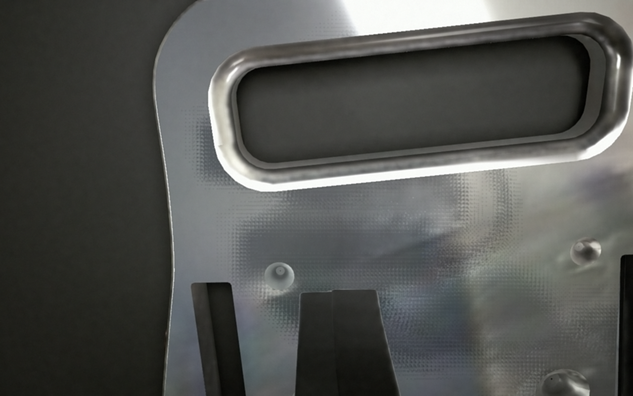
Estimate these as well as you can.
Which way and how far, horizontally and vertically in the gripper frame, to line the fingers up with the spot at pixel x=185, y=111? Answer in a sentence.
In the end effector's frame, pointing the fingers straight at the spot at pixel x=185, y=111 calls for a shift of 3.6 cm left and 2.5 cm up.
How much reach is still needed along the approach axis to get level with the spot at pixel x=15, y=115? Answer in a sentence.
Moving straight along its axis, the tool tip reaches the level of the spot at pixel x=15, y=115 after 9.7 cm.
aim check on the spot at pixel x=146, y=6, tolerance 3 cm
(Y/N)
N
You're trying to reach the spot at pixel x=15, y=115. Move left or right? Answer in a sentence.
In this image, the spot at pixel x=15, y=115 sits on the gripper's left.
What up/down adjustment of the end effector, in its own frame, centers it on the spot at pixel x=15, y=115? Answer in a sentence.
In gripper coordinates, the vertical correction needed to align with the spot at pixel x=15, y=115 is 2.1 cm up.
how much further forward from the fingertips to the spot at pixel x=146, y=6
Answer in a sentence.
For the fingertips to be even with the spot at pixel x=146, y=6, the arm must advance 9.8 cm.
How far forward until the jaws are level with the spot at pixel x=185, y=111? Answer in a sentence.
Ignoring sideways offset, the spot at pixel x=185, y=111 is ahead of the fingertips along the gripper's axis by 7.7 cm.
